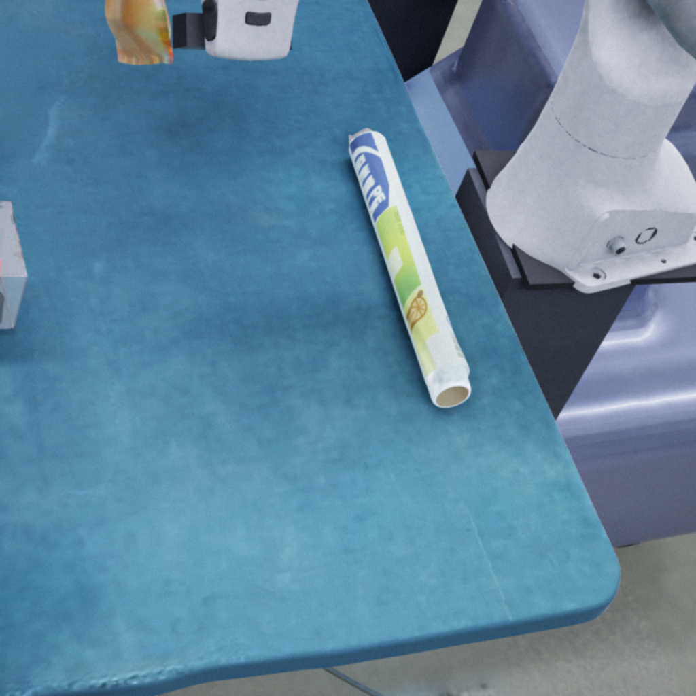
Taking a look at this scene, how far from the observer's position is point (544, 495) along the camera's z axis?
1.463m

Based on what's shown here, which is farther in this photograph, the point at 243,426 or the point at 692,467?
the point at 692,467

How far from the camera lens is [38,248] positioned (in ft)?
4.883

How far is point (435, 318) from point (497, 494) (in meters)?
0.165

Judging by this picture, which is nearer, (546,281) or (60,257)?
(60,257)

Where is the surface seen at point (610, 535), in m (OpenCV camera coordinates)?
(0.329, 0.236, 2.177)

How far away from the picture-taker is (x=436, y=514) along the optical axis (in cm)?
142.1

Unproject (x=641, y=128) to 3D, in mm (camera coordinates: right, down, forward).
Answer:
(256, -191, 1511)

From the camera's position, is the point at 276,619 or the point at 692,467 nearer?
the point at 276,619

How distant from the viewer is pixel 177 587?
51.86 inches

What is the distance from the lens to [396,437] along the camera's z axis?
146.1 centimetres

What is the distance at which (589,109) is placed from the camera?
1510 millimetres

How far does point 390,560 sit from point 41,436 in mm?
293

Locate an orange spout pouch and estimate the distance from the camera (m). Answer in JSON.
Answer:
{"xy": [140, 39], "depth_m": 1.479}

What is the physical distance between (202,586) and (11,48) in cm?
59.2

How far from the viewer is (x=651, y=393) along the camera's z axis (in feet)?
6.652

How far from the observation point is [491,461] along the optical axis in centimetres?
147.0

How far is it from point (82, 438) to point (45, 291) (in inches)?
5.97
